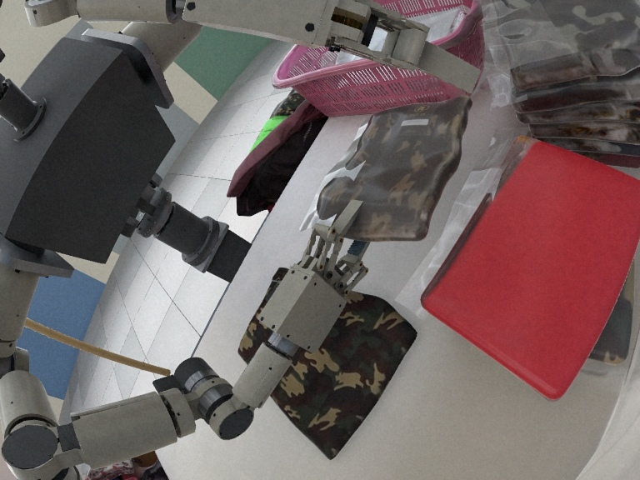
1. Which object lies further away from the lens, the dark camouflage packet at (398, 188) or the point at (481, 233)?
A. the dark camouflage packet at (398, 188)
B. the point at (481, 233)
A
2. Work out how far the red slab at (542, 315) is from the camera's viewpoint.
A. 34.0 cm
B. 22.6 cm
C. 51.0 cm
B
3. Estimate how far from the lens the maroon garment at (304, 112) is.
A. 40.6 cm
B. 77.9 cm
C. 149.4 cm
B
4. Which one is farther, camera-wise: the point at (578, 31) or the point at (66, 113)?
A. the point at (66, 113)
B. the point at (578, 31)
A
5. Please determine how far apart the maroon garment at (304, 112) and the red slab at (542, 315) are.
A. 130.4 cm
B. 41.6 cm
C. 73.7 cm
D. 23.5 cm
C
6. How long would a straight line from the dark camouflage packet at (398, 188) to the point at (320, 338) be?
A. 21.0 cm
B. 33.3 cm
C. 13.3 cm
A
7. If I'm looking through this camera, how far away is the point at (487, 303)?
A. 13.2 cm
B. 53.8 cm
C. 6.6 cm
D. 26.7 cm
D
